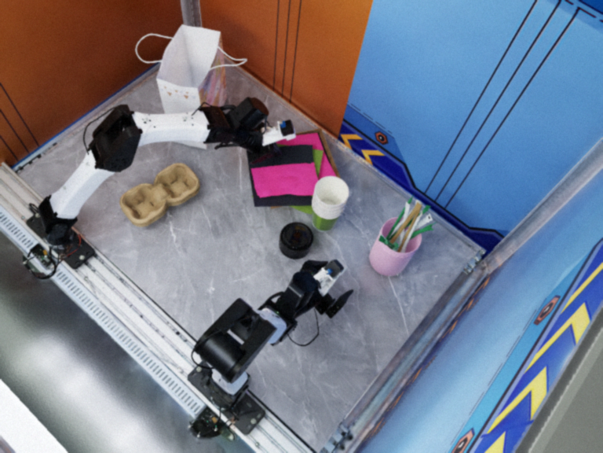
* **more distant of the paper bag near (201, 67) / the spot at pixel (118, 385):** the paper bag near (201, 67)
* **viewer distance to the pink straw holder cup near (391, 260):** 4.6 ft
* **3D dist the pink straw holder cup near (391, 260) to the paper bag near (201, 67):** 2.6 ft
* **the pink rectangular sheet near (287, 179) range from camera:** 5.0 ft
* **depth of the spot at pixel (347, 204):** 5.2 ft
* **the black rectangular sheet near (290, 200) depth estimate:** 4.9 ft
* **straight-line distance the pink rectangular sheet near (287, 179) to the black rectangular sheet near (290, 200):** 0.2 ft
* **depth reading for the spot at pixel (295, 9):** 4.7 ft
